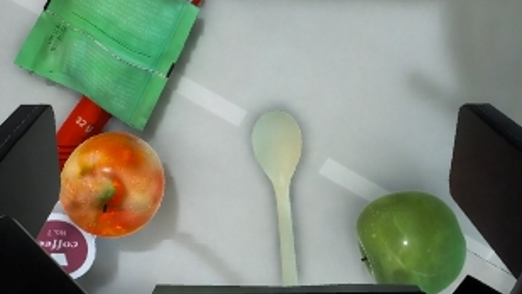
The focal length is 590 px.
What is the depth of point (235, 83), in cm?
40.5
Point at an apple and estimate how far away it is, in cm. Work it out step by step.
Position in the image: (107, 205)
Opposite edges: (111, 131), (111, 238)
Apparent size = 238 - 131 = 107 px
True size ~ 6.8 cm
Distance from the camera = focal length * true size / apparent size = 590 * 6.8 / 107 = 37.5 cm
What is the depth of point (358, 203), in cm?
42.3
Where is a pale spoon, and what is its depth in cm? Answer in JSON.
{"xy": [271, 141], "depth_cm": 41.1}
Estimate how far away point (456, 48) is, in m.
0.39
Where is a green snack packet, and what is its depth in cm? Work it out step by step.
Position in the image: (134, 26)
Opposite edges: (44, 6), (172, 69)
Apparent size = sqrt((172 - 44)**2 + (69 - 6)**2) = 143 px
True size ~ 9.7 cm
Distance from the camera = focal length * true size / apparent size = 590 * 9.7 / 143 = 40.0 cm
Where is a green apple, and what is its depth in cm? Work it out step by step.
Position in the image: (423, 252)
Opposite edges: (358, 243), (465, 243)
Apparent size = 465 - 358 = 107 px
True size ~ 6.5 cm
Distance from the camera = focal length * true size / apparent size = 590 * 6.5 / 107 = 35.8 cm
